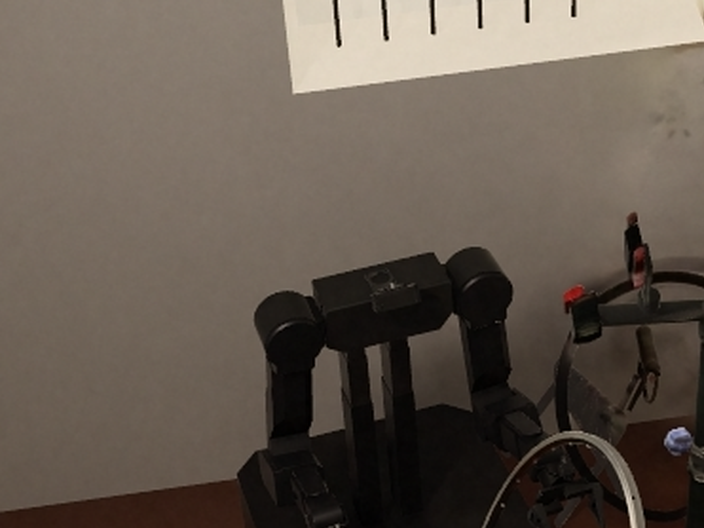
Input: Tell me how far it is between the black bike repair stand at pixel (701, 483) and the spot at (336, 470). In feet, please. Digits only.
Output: 3.6
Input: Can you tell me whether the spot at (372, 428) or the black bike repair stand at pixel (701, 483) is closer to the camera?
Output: black bike repair stand at pixel (701, 483)
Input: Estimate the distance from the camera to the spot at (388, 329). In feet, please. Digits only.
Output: 10.6
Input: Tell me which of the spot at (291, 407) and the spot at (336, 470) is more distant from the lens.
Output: spot at (336, 470)
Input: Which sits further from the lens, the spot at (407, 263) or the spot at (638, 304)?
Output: spot at (407, 263)
